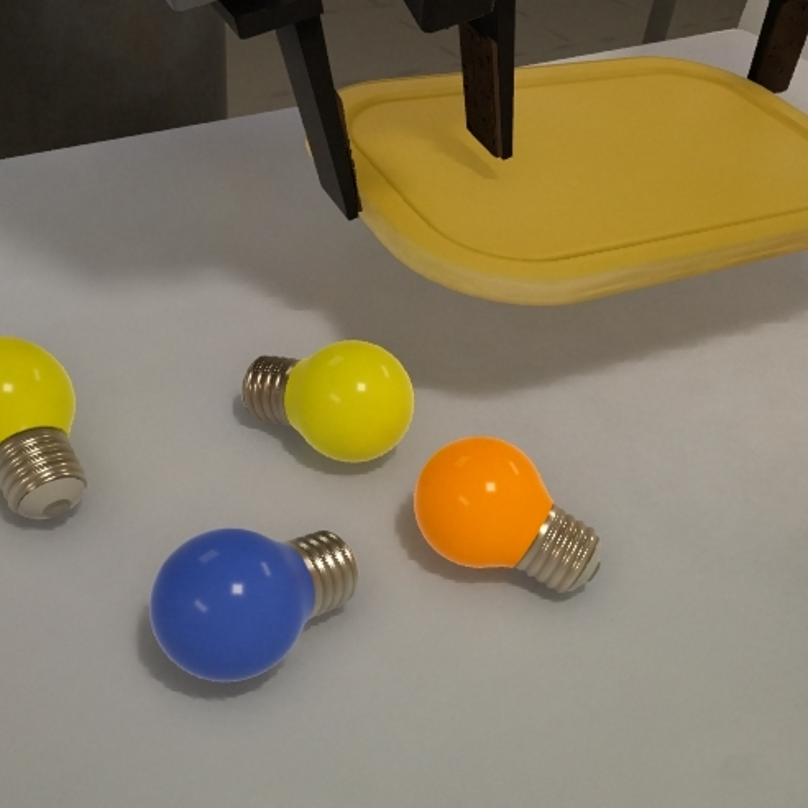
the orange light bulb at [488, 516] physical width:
0.04 m
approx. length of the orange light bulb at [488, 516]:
0.06 m
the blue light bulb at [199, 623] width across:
0.04 m
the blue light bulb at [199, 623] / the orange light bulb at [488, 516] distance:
0.09 m
